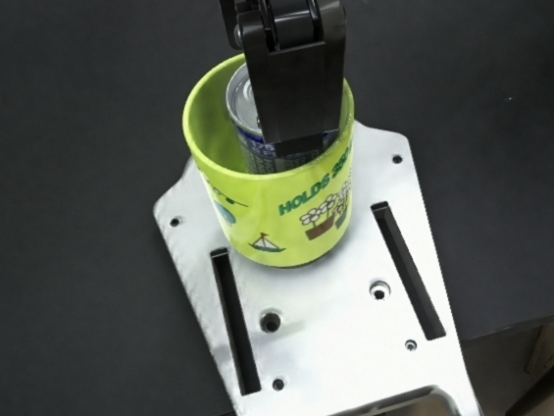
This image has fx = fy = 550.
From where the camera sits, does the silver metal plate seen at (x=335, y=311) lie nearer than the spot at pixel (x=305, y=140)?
No.
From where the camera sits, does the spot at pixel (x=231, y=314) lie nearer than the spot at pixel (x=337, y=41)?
No.
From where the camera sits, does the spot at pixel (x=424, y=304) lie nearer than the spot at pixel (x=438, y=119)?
Yes.
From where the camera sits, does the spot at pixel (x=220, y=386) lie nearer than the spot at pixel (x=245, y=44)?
No.
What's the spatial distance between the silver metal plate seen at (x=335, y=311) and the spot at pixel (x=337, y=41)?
Straight line: 221 millimetres.
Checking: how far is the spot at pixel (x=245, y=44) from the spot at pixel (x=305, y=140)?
I get 99 millimetres.
